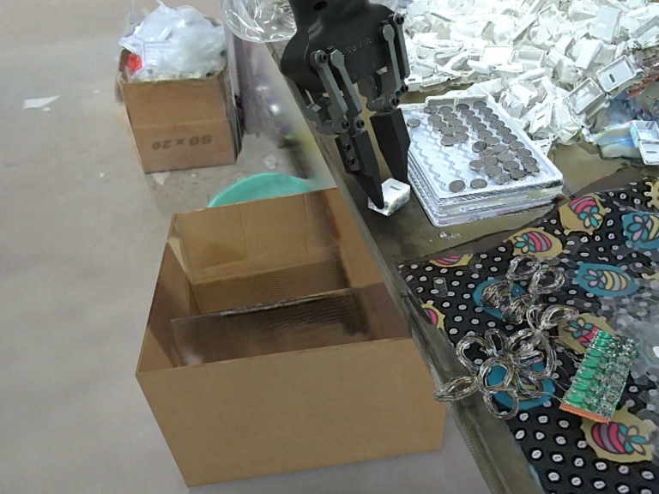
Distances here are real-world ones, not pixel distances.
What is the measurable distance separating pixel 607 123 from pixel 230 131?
1.397 m

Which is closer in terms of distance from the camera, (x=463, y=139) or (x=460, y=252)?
(x=460, y=252)

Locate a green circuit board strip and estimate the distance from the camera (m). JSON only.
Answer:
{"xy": [593, 388], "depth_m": 0.302}

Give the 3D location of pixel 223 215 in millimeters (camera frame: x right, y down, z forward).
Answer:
(-200, -59, 1138)

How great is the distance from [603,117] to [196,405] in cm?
67.4

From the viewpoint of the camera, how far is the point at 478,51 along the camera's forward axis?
583mm

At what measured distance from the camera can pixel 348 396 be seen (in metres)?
0.932

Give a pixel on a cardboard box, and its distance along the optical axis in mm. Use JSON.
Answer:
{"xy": [175, 138], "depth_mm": 1758}

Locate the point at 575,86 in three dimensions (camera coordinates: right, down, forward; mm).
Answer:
(220, -144, 537)

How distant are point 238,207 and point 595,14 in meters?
0.726

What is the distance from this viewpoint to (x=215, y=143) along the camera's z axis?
178.8cm

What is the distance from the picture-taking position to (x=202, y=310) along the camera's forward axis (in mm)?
1256

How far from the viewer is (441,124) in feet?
1.577

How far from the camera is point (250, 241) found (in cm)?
118.0

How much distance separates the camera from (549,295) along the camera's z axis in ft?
1.196

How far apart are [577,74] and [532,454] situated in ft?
1.298

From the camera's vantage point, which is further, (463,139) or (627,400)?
(463,139)

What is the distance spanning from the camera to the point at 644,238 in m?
0.394

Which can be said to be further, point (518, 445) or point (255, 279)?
point (255, 279)
